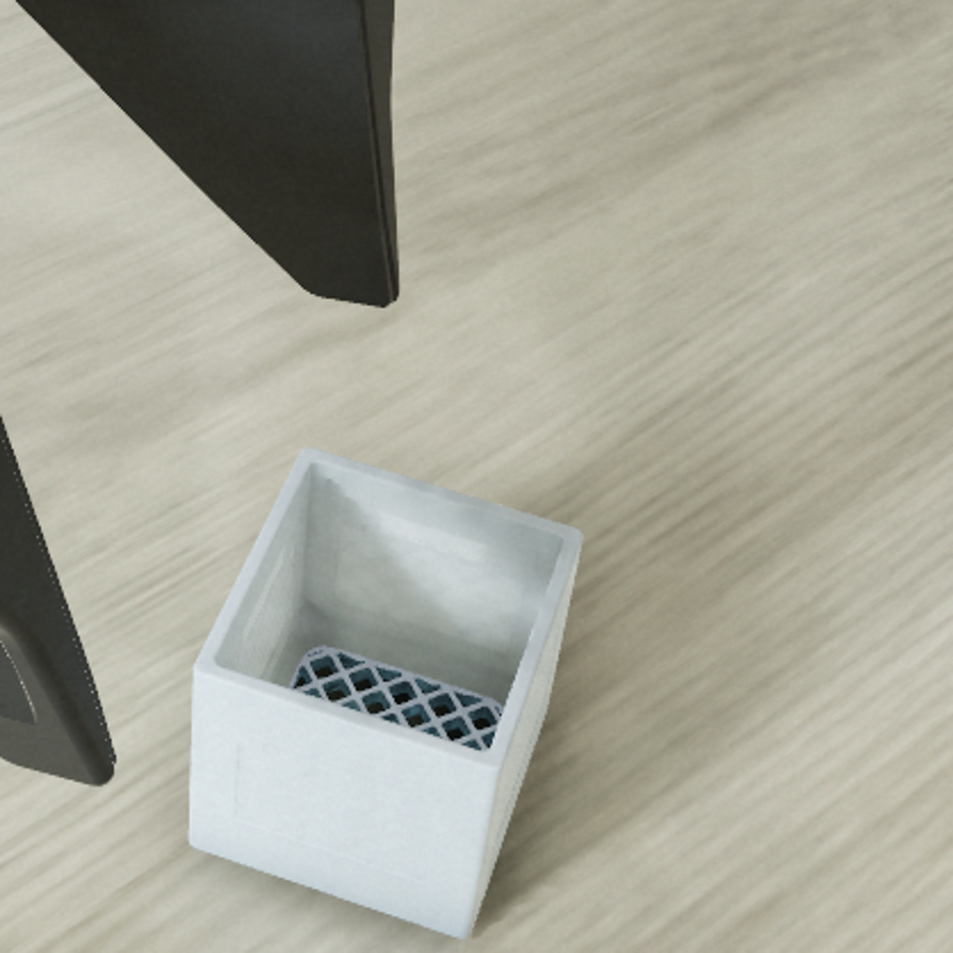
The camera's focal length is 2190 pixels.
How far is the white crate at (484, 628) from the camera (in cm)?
28.1
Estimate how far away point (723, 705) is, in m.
0.31
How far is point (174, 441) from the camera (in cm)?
33.9
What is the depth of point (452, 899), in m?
0.27
